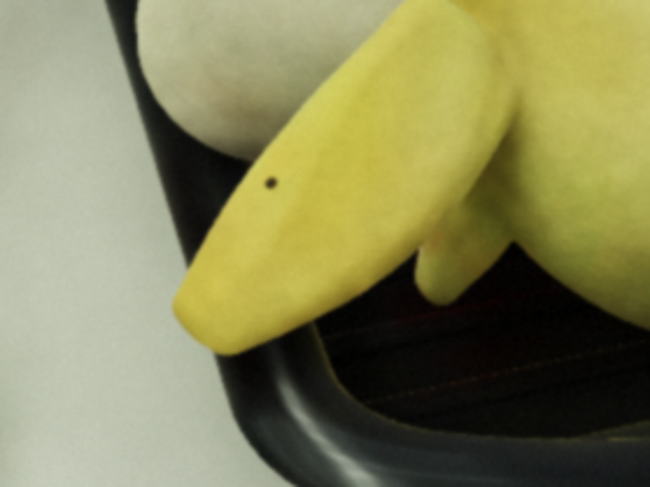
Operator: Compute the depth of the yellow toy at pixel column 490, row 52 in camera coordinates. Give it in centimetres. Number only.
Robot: 23.2
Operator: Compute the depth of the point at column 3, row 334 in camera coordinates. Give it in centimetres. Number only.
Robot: 28.6
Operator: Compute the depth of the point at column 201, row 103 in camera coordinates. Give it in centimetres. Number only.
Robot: 25.8
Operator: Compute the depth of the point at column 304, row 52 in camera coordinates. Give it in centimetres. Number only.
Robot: 24.5
